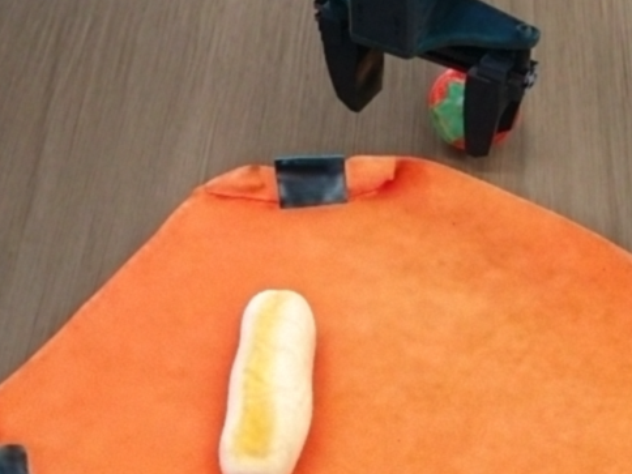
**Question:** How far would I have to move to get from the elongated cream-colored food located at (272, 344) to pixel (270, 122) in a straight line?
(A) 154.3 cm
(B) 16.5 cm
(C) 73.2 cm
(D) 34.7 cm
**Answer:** B

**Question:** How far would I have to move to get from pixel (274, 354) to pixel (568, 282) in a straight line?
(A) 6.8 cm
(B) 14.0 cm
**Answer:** B

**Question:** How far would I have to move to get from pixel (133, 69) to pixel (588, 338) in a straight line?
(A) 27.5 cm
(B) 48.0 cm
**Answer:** A

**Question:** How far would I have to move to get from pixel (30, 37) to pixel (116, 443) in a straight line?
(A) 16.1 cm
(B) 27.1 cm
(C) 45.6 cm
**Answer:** B

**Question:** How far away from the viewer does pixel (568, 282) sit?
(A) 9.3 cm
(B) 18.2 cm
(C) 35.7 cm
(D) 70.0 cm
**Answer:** D

